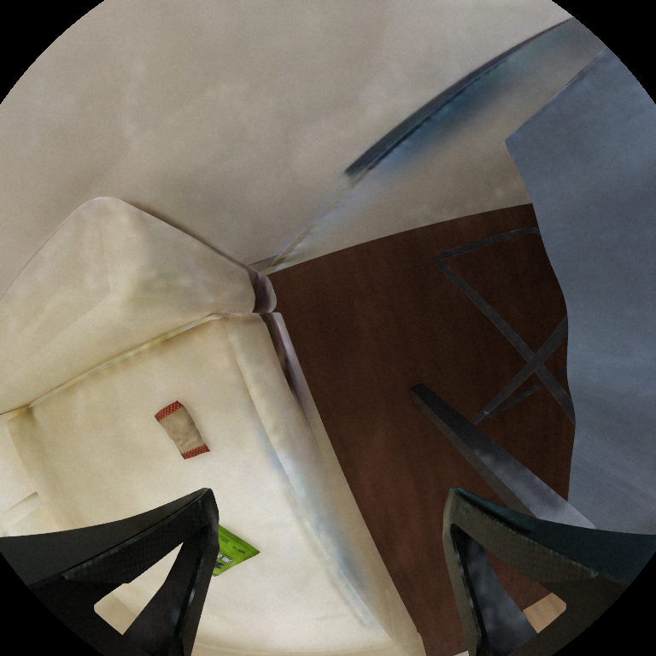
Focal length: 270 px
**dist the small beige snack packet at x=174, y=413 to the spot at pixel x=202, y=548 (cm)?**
28.2 cm

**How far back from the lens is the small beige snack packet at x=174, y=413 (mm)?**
292 mm

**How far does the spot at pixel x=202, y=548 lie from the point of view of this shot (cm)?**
5.8 cm

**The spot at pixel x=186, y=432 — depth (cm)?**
28.9 cm

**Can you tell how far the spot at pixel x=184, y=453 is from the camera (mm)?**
303 mm

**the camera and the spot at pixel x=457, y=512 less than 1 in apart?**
No

